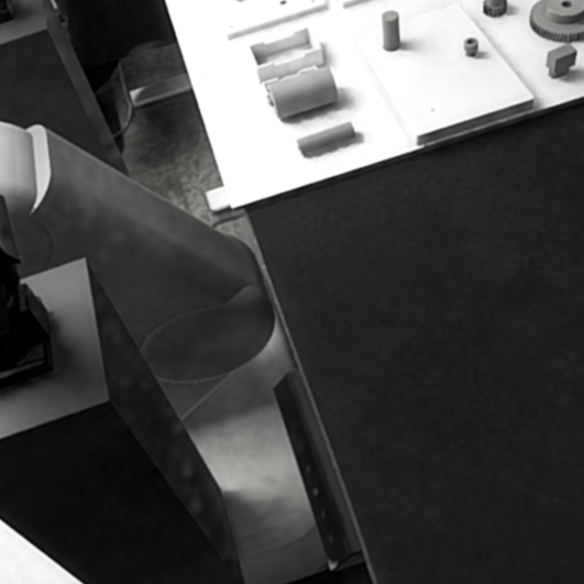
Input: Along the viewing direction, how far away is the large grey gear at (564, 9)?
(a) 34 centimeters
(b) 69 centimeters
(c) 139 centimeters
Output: (b)
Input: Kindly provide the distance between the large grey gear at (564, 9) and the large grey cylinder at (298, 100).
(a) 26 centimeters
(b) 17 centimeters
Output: (a)
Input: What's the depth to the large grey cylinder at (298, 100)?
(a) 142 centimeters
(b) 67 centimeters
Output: (b)
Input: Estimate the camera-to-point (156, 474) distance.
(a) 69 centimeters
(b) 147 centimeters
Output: (a)
